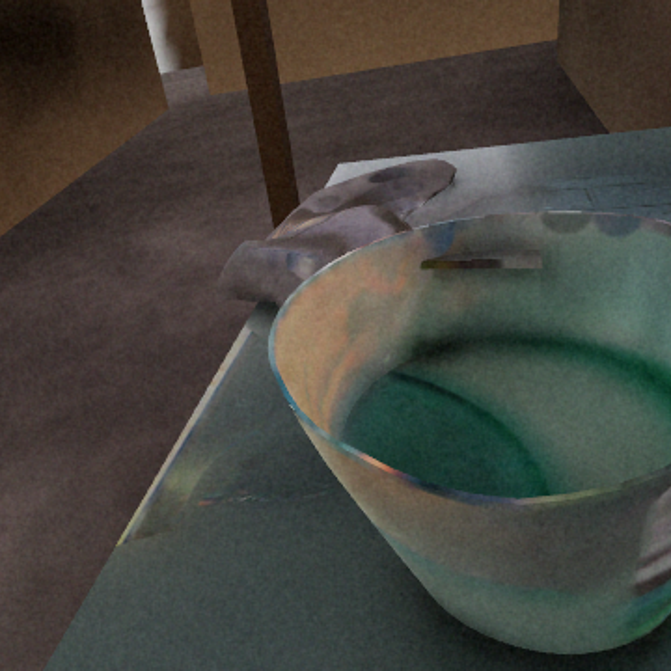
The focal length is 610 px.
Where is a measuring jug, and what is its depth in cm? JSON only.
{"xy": [576, 340], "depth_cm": 18.7}
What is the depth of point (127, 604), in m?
0.20
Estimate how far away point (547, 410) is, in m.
0.17
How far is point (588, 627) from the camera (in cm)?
13.9
